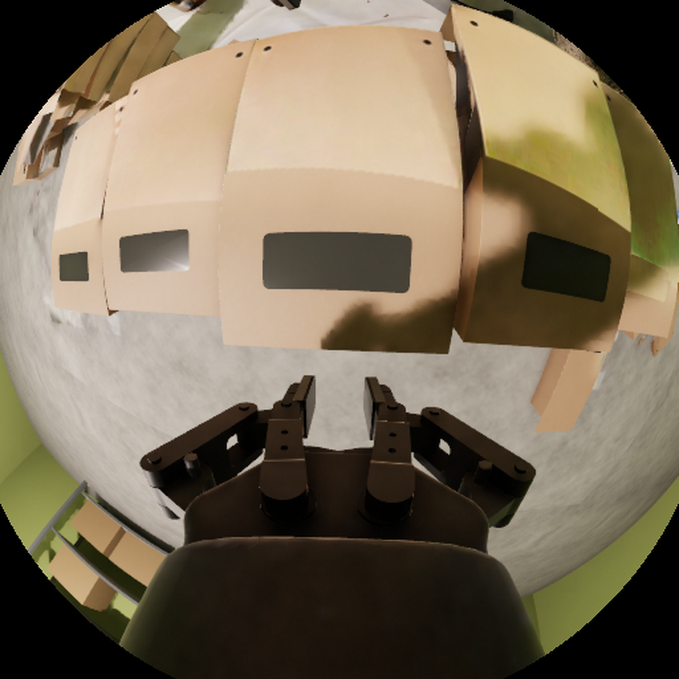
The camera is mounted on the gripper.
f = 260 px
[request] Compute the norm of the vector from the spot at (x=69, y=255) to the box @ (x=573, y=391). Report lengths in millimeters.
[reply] approx. 842 mm
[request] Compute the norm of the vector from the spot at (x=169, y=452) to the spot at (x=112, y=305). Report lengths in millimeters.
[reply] approx. 197 mm
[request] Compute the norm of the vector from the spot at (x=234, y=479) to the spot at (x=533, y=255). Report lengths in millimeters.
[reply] approx. 165 mm
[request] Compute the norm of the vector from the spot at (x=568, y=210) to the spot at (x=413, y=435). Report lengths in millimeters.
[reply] approx. 151 mm
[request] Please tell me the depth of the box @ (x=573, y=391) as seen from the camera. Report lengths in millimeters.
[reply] approx. 384 mm
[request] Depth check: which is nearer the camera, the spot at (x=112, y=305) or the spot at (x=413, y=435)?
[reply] the spot at (x=413, y=435)
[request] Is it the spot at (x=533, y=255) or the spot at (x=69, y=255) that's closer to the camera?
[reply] the spot at (x=533, y=255)
